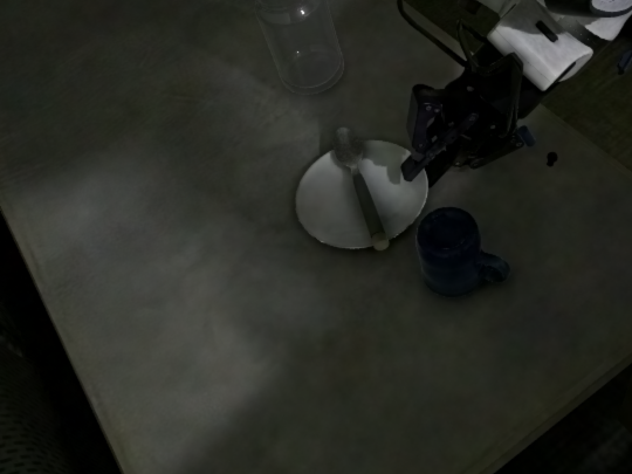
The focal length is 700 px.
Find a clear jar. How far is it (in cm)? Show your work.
Position in the image: (288, 4)
Edges: (265, 37), (331, 15)
Size in the image = sqrt((331 - 265)**2 + (37 - 15)**2) = 70 px
True size ~ 7.7 cm
Distance from the camera = focal length * true size / size in the image = 700 * 7.7 / 70 = 77.0 cm
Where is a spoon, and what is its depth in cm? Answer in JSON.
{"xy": [345, 145], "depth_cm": 76.5}
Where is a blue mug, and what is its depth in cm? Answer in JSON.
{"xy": [457, 269], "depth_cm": 61.9}
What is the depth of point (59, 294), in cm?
74.5
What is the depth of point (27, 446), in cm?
70.0
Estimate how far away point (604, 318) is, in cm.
61.9
